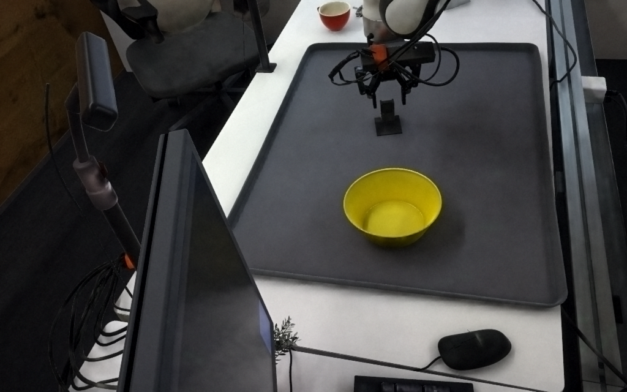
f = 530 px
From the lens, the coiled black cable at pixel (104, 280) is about 986mm away.
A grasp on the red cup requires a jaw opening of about 88mm.
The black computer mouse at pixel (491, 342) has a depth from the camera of 788mm.
